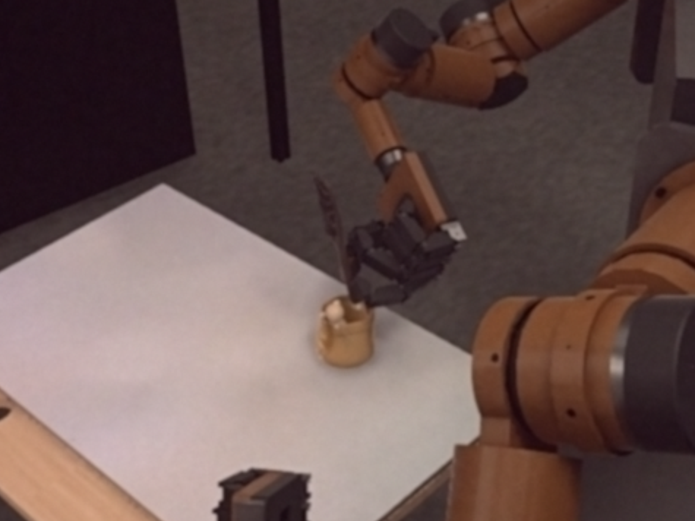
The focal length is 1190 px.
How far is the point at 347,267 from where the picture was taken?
1.623 m

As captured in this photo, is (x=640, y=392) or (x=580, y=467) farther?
(x=580, y=467)

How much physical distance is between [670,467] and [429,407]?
0.448 meters

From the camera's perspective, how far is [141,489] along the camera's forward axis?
151.1 centimetres

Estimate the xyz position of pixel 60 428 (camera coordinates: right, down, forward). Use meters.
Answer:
(-0.393, 0.229, 1.605)

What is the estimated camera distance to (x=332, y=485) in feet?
4.947

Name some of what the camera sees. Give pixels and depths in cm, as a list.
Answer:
- dark brown comb (322,183): 157.1 cm
- tan holder (341,328): 164.6 cm

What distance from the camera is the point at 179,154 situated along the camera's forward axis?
3201 mm

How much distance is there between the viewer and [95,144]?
3018 millimetres

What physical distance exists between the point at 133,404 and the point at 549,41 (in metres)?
0.837

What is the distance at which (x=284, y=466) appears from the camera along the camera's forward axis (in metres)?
1.537

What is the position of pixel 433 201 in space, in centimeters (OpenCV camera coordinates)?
(11.5, -7.9, 159.9)

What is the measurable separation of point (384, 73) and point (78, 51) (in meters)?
1.387

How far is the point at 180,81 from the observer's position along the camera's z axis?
3.093m

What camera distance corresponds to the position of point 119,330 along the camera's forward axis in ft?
5.806

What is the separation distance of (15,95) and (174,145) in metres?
0.501

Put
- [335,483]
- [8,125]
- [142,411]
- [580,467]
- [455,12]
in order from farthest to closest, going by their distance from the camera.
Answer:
[8,125] → [455,12] → [142,411] → [335,483] → [580,467]

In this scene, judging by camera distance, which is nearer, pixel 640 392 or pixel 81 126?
pixel 640 392
